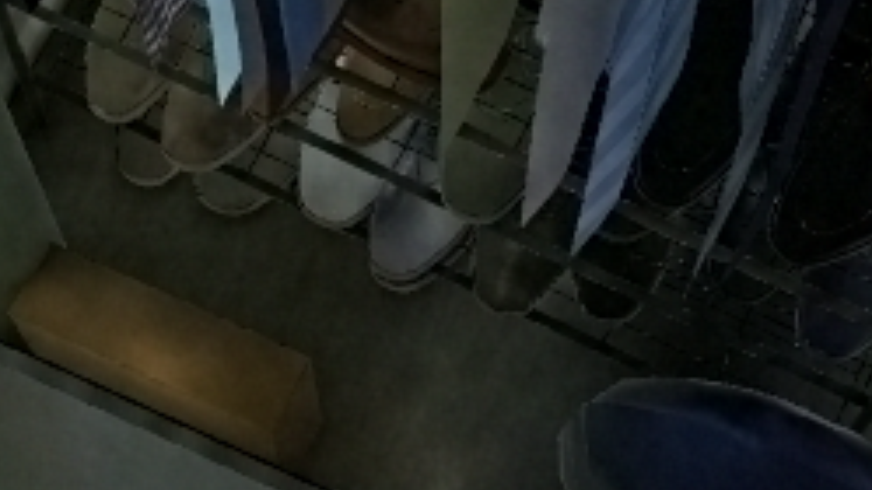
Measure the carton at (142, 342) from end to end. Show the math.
True span ≈ 32.9 cm
Edge pixels: (21, 287), (319, 423)
Apparent span = sqrt((319 - 21)^2 + (423 - 287)^2) = 328 px
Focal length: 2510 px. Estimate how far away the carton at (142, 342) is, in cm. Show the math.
Depth = focal length * true span / apparent span = 2510 * 32.9 / 328 = 251.8 cm
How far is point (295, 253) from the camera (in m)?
2.604
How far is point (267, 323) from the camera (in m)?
2.578
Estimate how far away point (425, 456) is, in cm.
253.2
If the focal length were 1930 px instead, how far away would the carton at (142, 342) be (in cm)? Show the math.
Depth = focal length * true span / apparent span = 1930 * 32.9 / 328 = 193.6 cm
